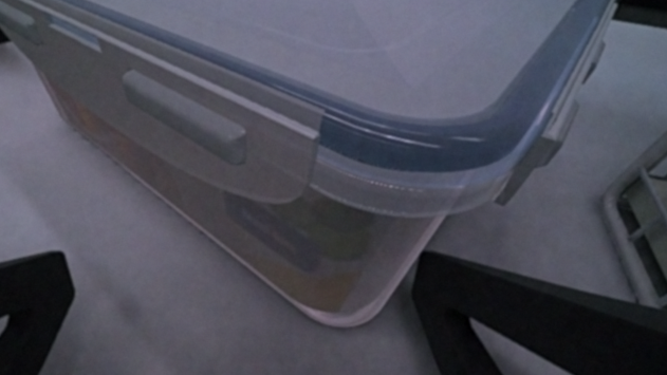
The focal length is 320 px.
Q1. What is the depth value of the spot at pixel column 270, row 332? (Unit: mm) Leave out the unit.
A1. 86

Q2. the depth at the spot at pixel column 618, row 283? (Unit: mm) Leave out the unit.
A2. 124

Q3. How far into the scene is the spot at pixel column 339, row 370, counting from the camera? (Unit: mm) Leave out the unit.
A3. 83

